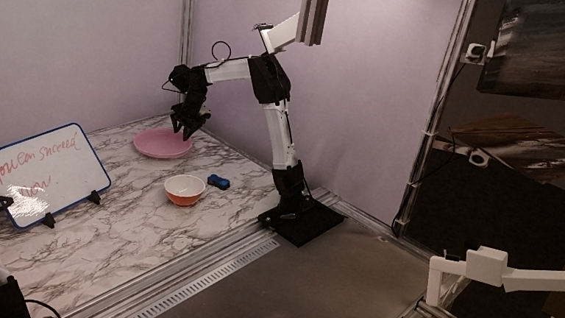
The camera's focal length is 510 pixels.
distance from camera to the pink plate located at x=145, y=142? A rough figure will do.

It's about 177 centimetres away.

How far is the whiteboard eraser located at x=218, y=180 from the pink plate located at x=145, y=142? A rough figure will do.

It comes to 35 centimetres.

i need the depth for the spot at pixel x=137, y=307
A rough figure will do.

Close to 113 centimetres.

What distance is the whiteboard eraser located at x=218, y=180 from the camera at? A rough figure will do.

Roughly 160 centimetres from the viewpoint.

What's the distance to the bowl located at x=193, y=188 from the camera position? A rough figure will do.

Depth: 153 centimetres.

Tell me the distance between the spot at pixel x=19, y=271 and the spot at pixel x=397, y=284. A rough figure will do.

I get 92 centimetres.

